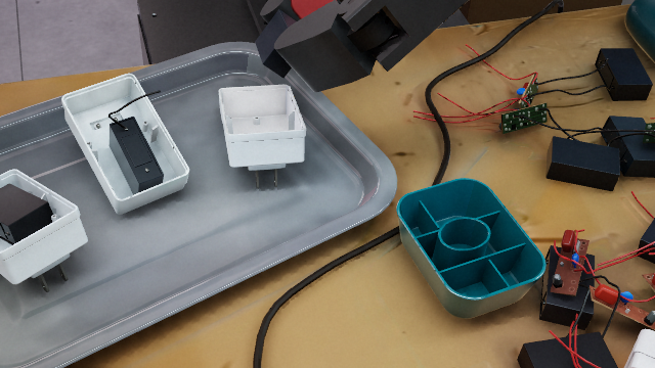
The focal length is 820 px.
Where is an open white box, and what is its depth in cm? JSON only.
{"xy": [263, 110], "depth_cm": 61.0}
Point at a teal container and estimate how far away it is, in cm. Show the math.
Position in the image: (452, 243)
Edge pixels: (429, 186), (508, 304)
Size in the image = sqrt((508 - 429)^2 + (304 - 186)^2) = 142 px
Real size ≈ 9.1 cm
Distance = focal length * real size / size in the image = 820 * 9.1 / 142 = 52.5 cm
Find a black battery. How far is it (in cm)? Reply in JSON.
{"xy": [133, 166], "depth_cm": 52.4}
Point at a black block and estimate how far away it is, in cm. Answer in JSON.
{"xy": [612, 75], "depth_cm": 65.6}
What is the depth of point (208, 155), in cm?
58.0
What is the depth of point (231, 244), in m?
0.526
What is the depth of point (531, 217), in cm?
56.2
